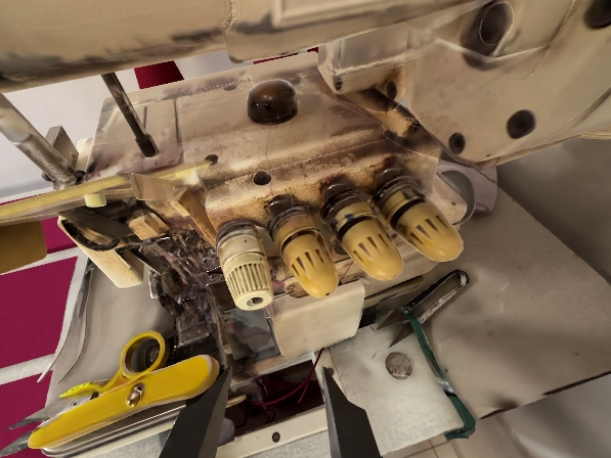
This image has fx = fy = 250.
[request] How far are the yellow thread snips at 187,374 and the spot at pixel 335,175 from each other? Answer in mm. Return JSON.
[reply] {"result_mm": 131}
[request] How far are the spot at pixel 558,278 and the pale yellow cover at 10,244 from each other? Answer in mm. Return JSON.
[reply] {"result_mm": 412}
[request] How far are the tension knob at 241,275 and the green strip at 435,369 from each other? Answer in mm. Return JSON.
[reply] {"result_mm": 213}
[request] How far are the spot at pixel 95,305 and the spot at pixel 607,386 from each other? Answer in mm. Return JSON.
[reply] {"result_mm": 575}
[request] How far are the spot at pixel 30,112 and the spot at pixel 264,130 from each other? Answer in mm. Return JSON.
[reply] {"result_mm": 466}
